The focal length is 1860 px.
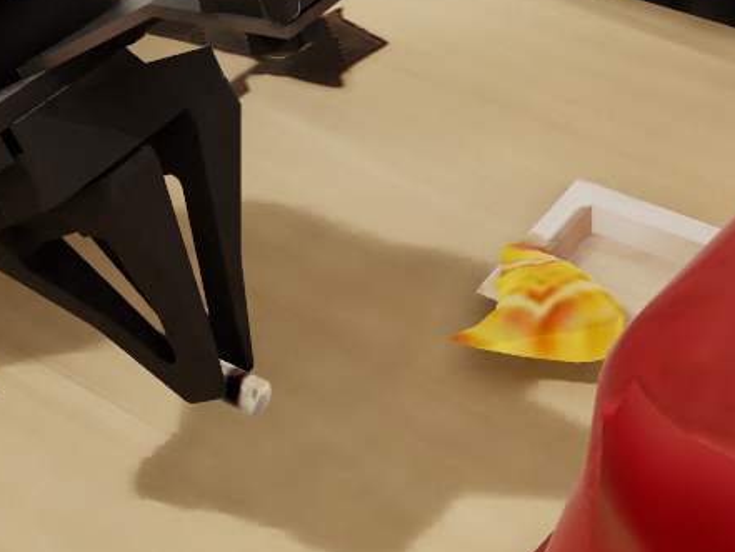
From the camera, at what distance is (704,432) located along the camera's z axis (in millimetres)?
389

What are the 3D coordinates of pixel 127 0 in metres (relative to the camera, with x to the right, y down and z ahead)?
(-0.059, -0.068, 0.455)

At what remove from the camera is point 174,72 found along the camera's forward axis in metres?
0.468

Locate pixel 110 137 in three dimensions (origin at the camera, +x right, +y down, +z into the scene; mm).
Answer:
(-62, -34, 448)

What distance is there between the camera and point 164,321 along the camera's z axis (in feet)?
1.574

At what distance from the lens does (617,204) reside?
0.646 meters

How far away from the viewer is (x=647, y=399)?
39.9 centimetres

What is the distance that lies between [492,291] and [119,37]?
0.630ft

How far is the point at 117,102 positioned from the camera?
453 mm

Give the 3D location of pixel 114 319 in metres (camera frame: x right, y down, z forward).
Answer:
(-0.068, 0.012, 0.491)

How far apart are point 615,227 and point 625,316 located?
0.145 feet

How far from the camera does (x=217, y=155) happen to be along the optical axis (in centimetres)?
47.5

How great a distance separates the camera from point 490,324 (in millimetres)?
582

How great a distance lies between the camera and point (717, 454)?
387 millimetres
